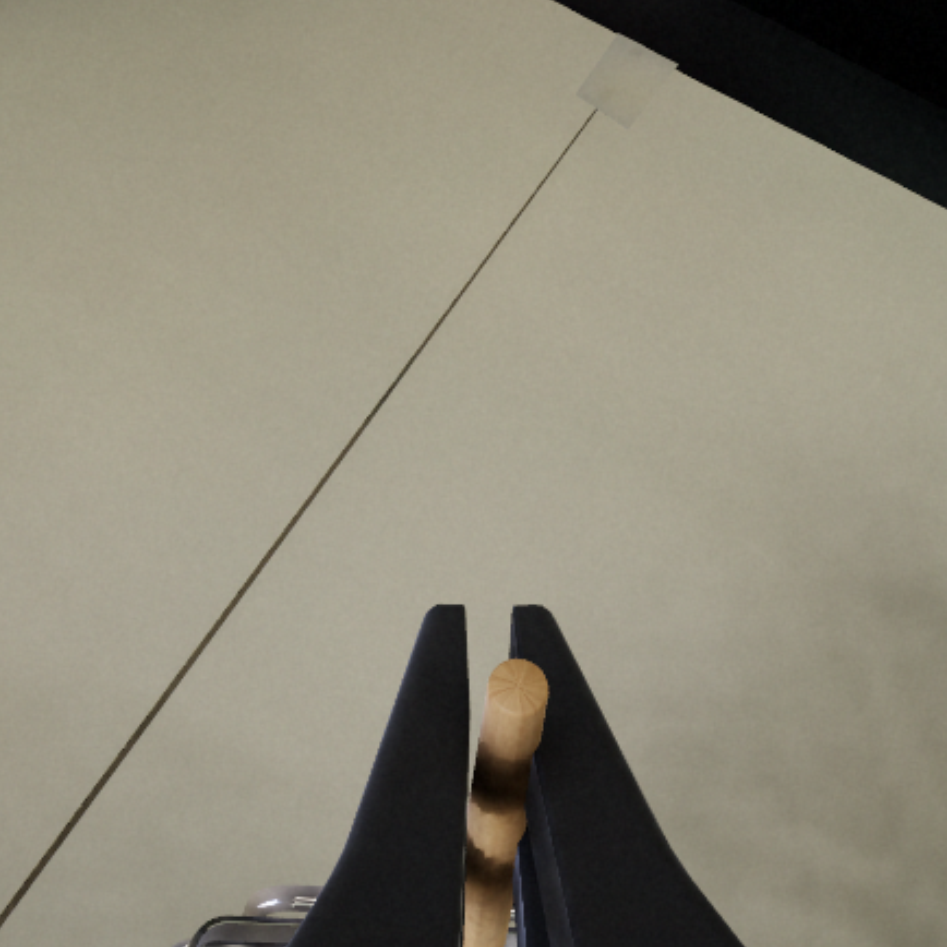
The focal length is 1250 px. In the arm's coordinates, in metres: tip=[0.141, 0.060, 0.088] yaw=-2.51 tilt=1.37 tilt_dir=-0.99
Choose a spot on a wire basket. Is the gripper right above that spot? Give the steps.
Wire basket: at (276, 939)
Spot straight below the gripper: (312, 924)
Gap right in the image ≈ -0.004 m
Gap up in the image ≈ 0.000 m
Image right, in the arm's axes = (cos(yaw), sin(yaw)) = (cos(-2.51), sin(-2.51)) = (-0.807, -0.590)
Image up, in the arm's axes = (-sin(yaw), cos(yaw)) = (0.590, -0.807)
Move = gap right × image right + gap up × image up = -0.004 × (-0.807, -0.590) + 0.000 × (0.590, -0.807) = (0.003, 0.002) m
New position = tip + move = (0.141, 0.060) + (0.003, 0.002) = (0.144, 0.062) m
Length of the move = √(0.003² + 0.002²) = 0.004 m
Lined up (within 0.02 m)? 0.004 < 0.02, so yes
